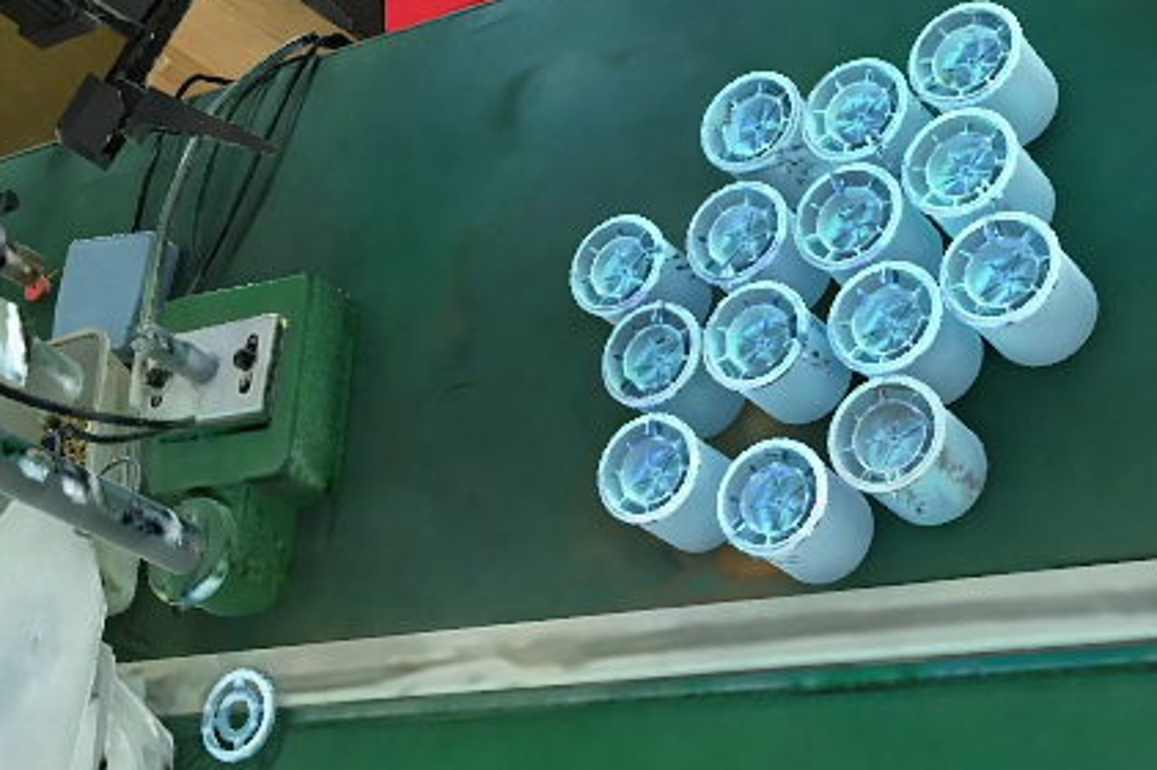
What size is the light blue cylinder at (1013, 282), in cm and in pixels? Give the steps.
Physical size: about 7.5 cm
Endpoints: (962, 231), (1079, 349)
Size in the image = sqrt((1079 - 962)^2 + (349 - 231)^2) = 166 px
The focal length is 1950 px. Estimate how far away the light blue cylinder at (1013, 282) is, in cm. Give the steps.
Distance from the camera = focal length * physical size / size in the image = 1950 * 7.5 / 166 = 88.1 cm
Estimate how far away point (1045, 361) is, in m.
0.88
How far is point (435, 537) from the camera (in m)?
1.06
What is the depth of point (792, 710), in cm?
89.6
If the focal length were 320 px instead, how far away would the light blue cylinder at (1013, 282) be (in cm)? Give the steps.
Distance from the camera = focal length * physical size / size in the image = 320 * 7.5 / 166 = 14.5 cm
